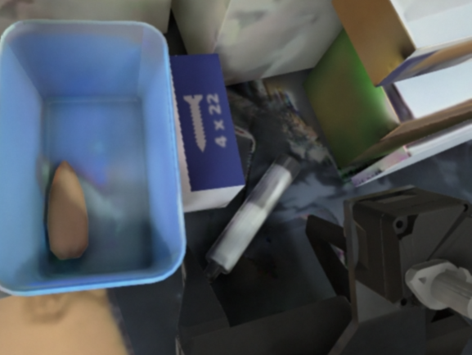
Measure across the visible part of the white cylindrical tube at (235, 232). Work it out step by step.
Actual size ≈ 1.7 cm
Opposite edges: (226, 226), (250, 243)
Apparent size = √((250 - 226)² + (243 - 226)²) = 29 px
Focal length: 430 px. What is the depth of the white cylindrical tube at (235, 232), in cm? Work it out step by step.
Depth = focal length · actual size / apparent size = 430 · 1.7 / 29 = 25.2 cm
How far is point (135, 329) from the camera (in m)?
0.24
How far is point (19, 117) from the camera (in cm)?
18.2
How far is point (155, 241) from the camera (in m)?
0.20
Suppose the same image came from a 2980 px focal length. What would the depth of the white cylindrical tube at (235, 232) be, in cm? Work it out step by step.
Depth = focal length · actual size / apparent size = 2980 · 1.7 / 29 = 174.7 cm
